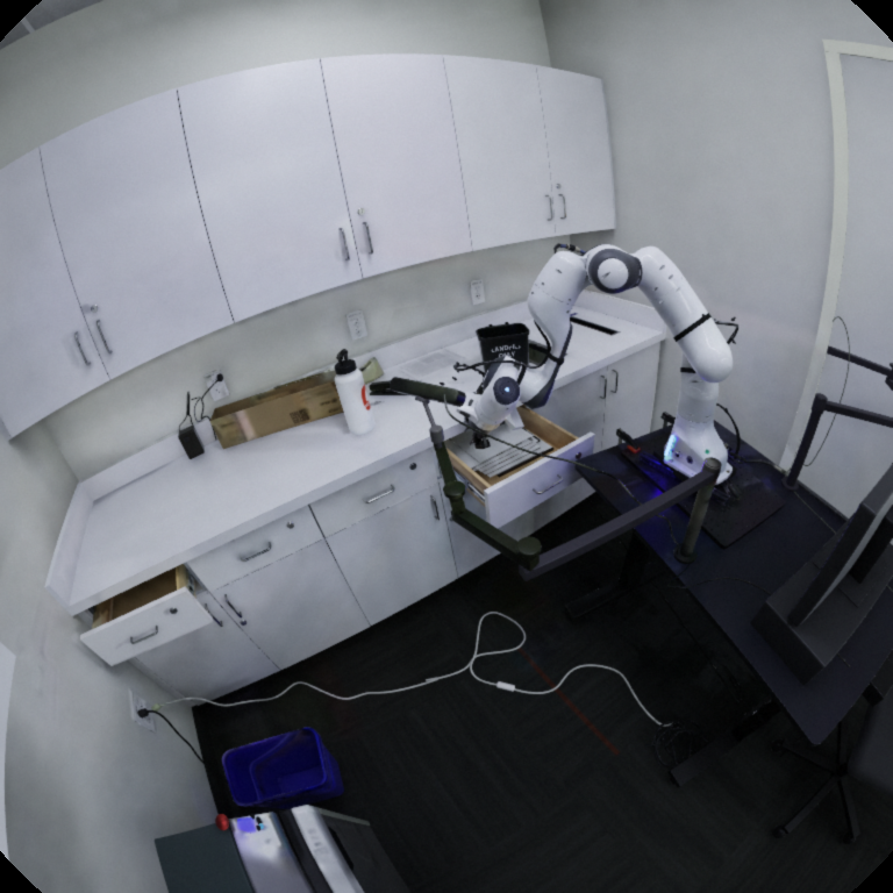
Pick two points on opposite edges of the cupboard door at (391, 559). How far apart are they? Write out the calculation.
Physical size ≈ 42.1 cm
Opposite edges: (347, 581), (448, 533)
Size in pixels = √((448 - 347)² + (581 - 533)²) = 112 px
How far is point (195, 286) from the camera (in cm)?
97.8
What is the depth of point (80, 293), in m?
0.785
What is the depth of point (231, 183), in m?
0.894
